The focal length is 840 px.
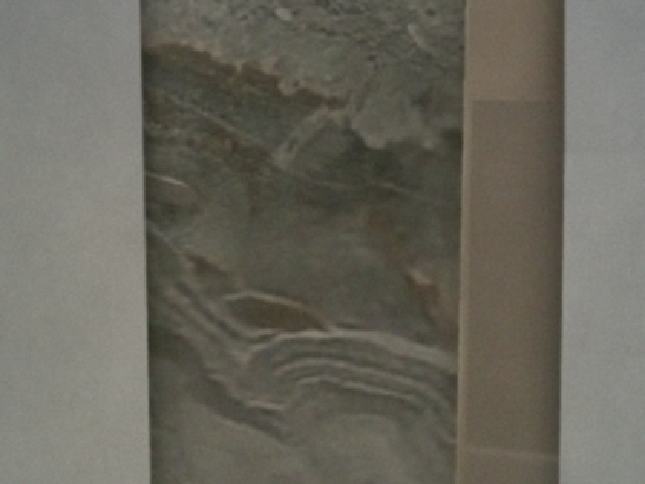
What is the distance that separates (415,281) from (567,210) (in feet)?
0.086

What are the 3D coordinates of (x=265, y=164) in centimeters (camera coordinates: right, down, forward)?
(-0.9, -1.3, 13.8)

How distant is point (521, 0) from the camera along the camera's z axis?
0.139 meters

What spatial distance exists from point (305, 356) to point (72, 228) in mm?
43

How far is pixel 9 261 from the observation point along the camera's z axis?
0.135 m

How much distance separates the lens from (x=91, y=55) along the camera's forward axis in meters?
0.138

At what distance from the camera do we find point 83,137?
0.137 metres

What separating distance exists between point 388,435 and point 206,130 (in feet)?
0.190

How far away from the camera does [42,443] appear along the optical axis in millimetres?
133

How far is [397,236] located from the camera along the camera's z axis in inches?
5.40

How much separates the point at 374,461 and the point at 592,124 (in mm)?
64

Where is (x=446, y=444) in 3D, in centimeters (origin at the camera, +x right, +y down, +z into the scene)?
(2.0, 3.3, 13.4)

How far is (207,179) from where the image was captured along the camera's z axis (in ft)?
0.453

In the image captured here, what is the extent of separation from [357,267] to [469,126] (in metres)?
0.029

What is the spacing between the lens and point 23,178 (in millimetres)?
136

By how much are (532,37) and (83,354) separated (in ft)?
0.291

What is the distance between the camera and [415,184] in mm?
138

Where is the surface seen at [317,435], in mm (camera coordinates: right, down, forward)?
(-1, 31, 135)
